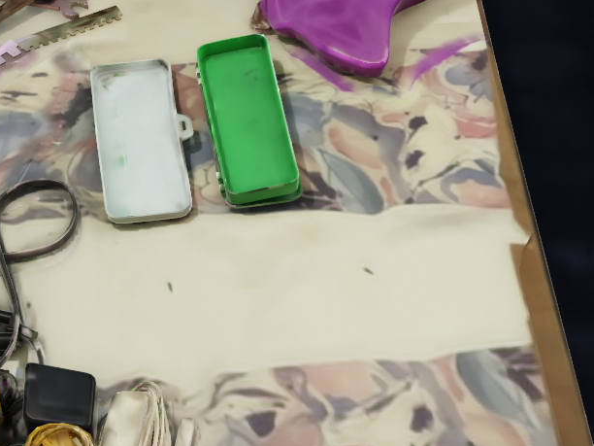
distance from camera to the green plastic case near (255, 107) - 1.74 meters
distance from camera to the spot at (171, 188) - 1.68 meters
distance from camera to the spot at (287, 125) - 1.74 meters
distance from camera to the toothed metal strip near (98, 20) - 1.84 meters
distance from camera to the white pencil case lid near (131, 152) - 1.71 meters
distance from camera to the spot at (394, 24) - 1.83 meters
